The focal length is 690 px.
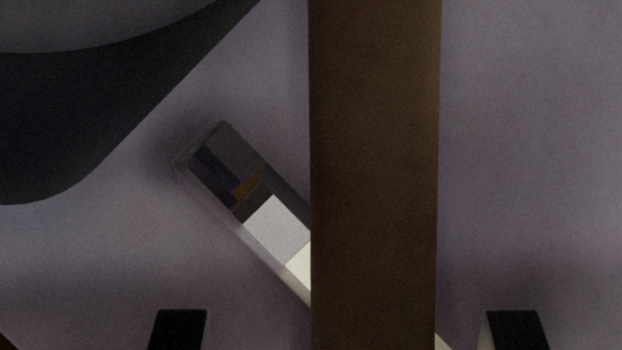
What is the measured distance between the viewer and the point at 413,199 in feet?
0.319

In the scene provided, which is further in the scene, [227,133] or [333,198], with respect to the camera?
[227,133]

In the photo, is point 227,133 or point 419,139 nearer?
point 419,139

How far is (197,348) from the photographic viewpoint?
0.085 meters

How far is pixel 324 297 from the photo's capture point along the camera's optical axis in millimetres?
100

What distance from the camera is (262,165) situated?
1.071ft

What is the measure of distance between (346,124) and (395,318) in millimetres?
29

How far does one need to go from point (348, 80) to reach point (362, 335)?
0.120 ft

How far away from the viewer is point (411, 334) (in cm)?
9.9

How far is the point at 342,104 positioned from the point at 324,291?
0.088 ft

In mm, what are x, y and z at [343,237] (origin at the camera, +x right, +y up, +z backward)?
(5, -9, -98)

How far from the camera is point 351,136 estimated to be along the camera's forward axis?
0.097m

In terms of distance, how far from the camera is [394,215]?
0.320 ft

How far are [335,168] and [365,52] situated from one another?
1.7cm

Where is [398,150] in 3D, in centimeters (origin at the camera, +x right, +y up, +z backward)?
(1.2, 0.3, -9.7)

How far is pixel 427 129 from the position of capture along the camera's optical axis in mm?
96

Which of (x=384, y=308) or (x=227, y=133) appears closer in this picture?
(x=384, y=308)

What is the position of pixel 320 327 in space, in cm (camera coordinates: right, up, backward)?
(0.1, -2.2, -10.0)

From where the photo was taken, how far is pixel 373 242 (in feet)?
0.322
